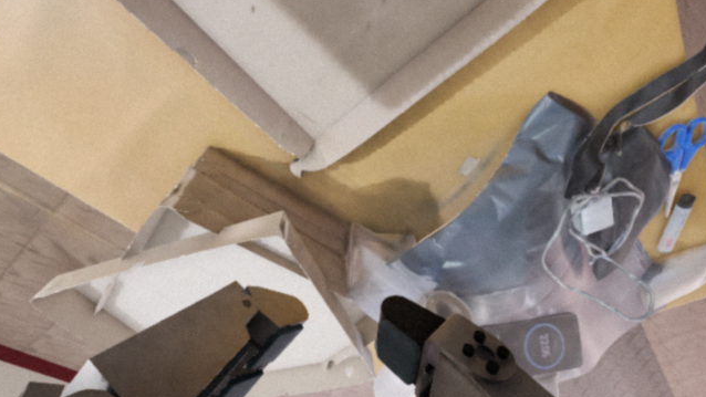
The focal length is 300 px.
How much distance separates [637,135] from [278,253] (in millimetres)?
473

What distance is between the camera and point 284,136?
0.363 m

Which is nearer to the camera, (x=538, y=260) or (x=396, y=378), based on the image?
(x=538, y=260)

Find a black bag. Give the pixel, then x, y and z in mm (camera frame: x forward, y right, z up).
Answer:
[643, 150], at (402, 370, 62)

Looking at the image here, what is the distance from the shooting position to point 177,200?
31.2 cm

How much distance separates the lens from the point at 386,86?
0.350 meters

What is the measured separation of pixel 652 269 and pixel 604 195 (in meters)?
0.339

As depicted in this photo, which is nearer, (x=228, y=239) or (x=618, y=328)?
(x=228, y=239)

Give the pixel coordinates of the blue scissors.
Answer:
(681, 154)

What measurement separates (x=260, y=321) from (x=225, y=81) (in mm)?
291

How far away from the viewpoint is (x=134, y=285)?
39.4 cm

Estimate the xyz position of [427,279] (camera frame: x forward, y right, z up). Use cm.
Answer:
(39.2, 9.3, -10.2)

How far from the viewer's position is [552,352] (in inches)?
17.75

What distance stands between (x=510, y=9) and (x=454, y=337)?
0.320 m

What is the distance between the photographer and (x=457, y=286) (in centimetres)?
39.3

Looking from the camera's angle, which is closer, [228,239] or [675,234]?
[228,239]

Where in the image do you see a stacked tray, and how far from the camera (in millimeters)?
(235, 209), 364 millimeters

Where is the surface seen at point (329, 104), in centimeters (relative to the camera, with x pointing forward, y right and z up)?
(36.3, -3.1, 11.6)

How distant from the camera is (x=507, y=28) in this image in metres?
0.297

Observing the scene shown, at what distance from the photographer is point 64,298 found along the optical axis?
0.383m
